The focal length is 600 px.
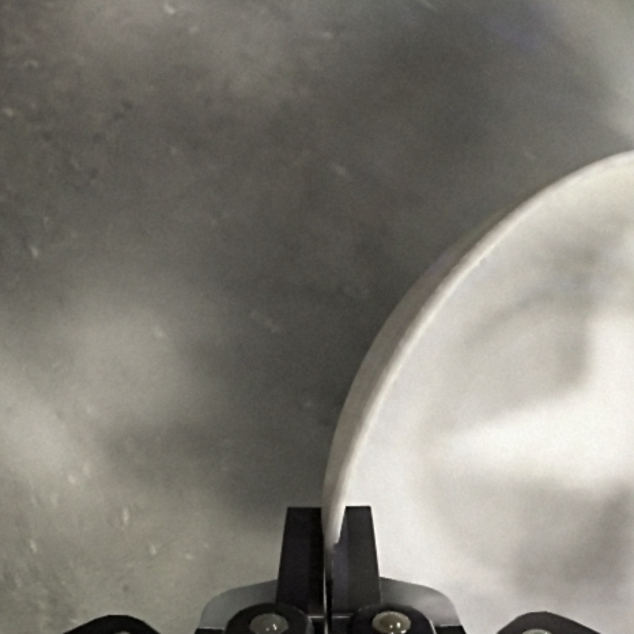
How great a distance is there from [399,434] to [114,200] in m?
0.13

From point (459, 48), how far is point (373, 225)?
81 millimetres

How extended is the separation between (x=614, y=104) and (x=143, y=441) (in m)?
0.24

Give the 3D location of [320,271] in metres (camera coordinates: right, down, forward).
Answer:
(0.001, -0.017, 0.220)

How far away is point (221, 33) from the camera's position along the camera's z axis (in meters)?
0.20

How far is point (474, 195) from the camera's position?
22.4 centimetres

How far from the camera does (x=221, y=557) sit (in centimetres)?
22.9

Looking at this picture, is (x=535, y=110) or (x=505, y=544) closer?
(x=505, y=544)

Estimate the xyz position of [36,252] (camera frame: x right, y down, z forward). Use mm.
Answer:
(-103, -26, 203)

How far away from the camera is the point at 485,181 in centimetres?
22.4

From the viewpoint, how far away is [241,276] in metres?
0.22

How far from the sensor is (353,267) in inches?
8.71

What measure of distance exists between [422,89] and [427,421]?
0.423 feet

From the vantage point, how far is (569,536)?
0.18 meters

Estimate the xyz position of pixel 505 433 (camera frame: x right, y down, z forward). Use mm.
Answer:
(56, 34, 168)

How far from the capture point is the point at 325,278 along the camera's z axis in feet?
0.72

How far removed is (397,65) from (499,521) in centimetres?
16.7

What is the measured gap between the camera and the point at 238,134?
0.684 ft

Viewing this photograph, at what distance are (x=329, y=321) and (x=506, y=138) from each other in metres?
0.10
